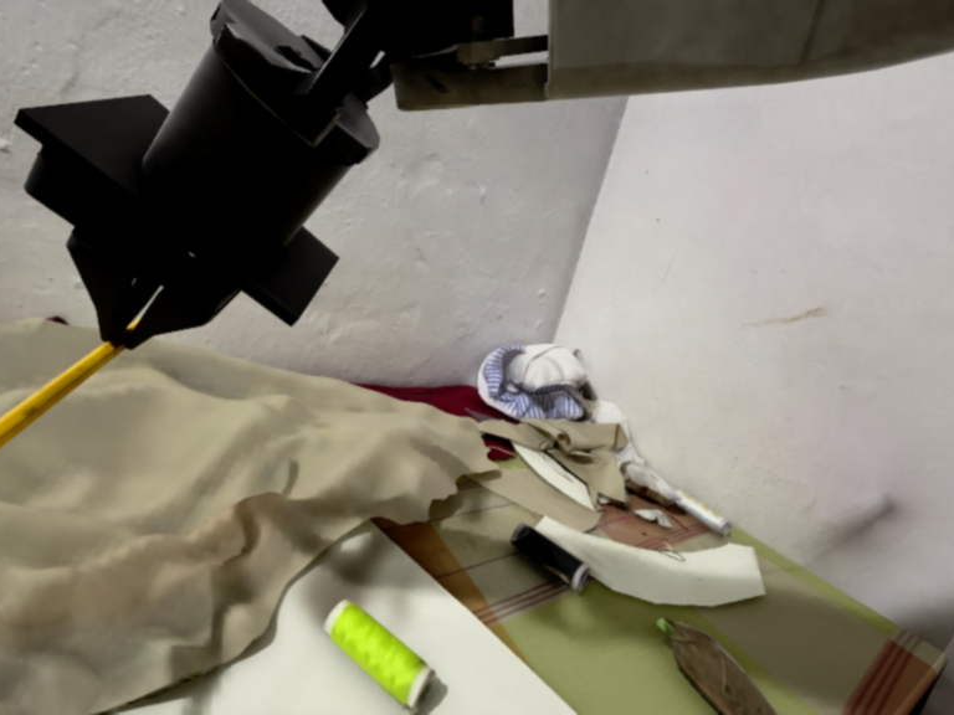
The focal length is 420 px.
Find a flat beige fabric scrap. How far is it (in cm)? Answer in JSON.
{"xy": [575, 515], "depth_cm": 43.9}
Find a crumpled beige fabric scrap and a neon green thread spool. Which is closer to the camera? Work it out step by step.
Crumpled beige fabric scrap: at (589, 441), depth ≈ 58.3 cm
Neon green thread spool: at (410, 683), depth ≈ 20.9 cm
Depths: 20.9 < 58.3
Closer: neon green thread spool
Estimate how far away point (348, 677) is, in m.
0.222
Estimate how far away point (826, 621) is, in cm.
37.8
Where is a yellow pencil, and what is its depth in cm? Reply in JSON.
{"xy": [6, 430], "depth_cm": 15.0}
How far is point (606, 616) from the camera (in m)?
0.316
